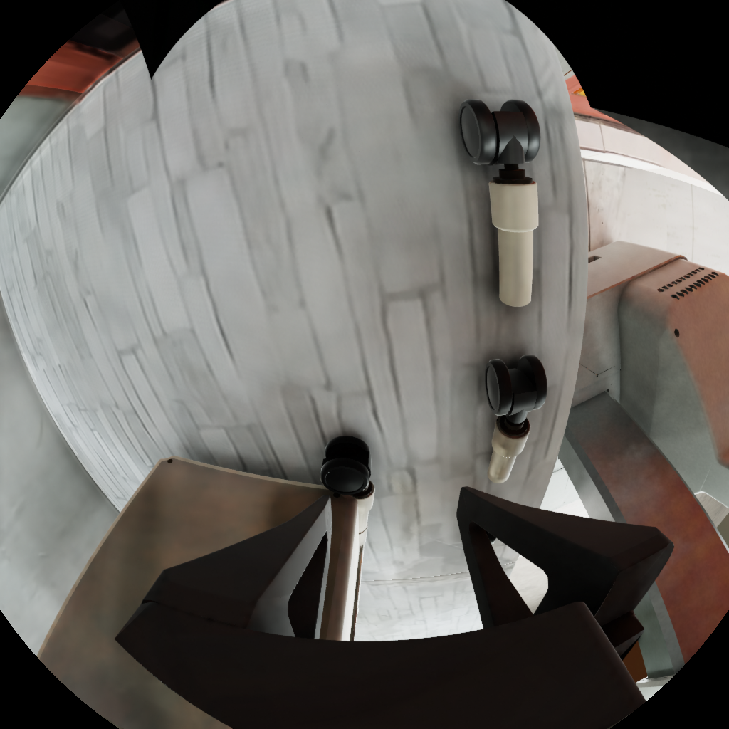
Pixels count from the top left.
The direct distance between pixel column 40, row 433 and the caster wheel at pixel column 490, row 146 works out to 48.7 centimeters.
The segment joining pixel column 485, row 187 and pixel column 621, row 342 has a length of 44.9 centimeters.
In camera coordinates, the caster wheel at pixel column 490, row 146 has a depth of 8.5 centimeters.
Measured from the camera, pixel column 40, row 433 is 20.8 centimeters away.
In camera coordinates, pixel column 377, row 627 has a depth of 39.5 centimeters.
